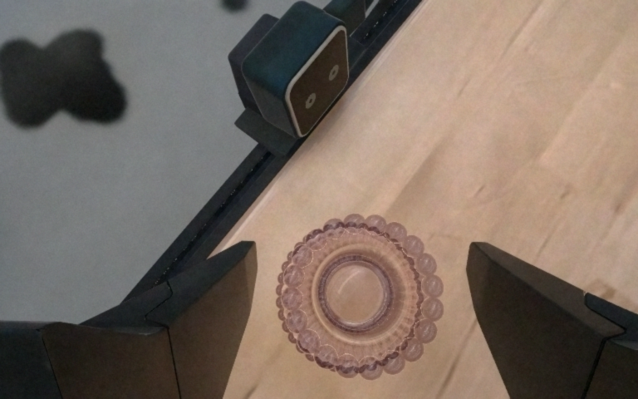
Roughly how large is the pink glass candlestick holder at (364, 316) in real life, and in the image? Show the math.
Real size ~ 3.8 cm
Opposite edges: (312, 229), (405, 361)
Apparent size = sqrt((405 - 312)**2 + (361 - 229)**2) = 161 px
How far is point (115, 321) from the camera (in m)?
0.063
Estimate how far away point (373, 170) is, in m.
0.196
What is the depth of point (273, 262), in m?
0.186
